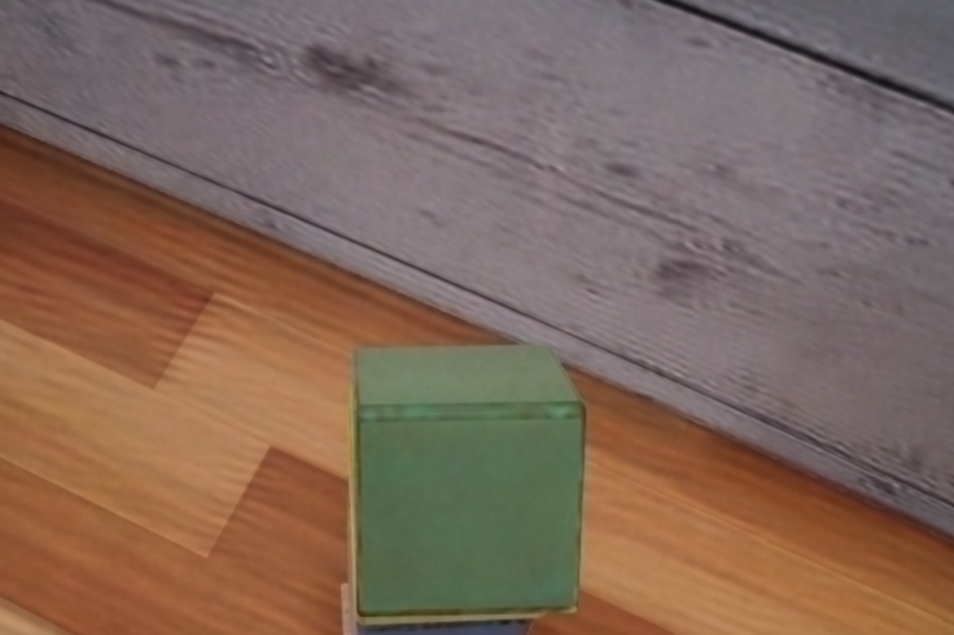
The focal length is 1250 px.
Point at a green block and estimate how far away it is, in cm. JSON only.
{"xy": [491, 436], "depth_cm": 15.7}
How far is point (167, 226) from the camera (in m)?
0.314
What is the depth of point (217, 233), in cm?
31.3
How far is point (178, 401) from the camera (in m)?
0.294
